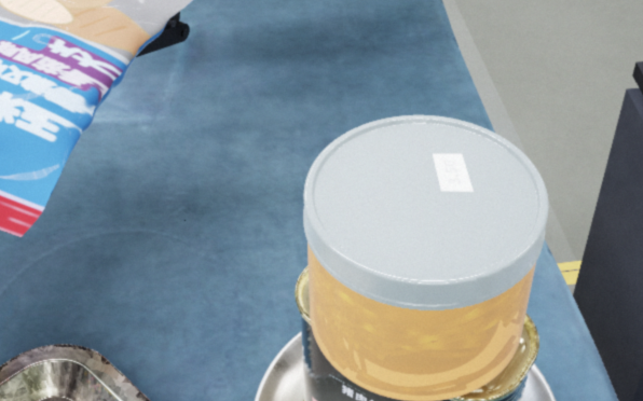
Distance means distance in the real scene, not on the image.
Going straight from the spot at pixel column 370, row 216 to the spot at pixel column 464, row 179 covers 1.5 inches.
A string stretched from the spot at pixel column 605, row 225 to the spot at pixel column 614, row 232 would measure 0.7 inches.
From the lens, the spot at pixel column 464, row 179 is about 13.0 inches away.
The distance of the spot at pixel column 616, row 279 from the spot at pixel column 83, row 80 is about 18.7 inches.
